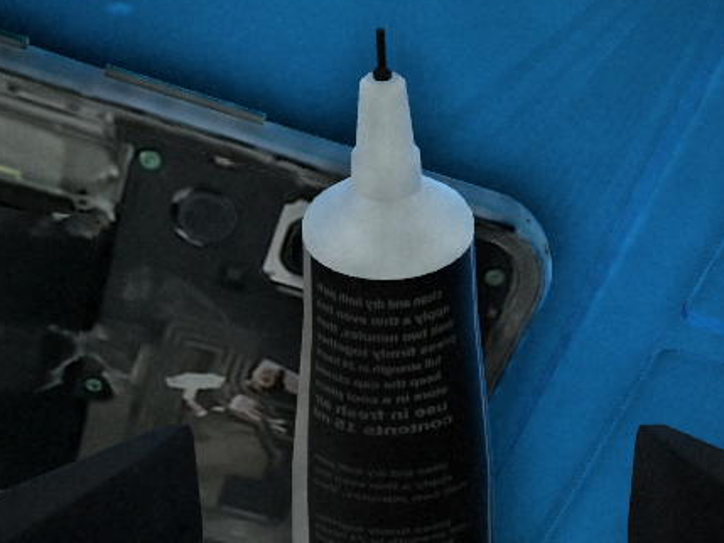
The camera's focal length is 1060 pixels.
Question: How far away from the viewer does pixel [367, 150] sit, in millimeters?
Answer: 108 mm

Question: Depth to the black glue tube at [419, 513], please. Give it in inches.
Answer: 5.1 in

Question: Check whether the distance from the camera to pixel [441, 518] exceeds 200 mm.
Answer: no

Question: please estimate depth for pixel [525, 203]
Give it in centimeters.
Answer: 13.4 cm

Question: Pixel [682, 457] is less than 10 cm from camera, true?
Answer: yes

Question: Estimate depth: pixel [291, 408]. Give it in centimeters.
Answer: 14.4 cm

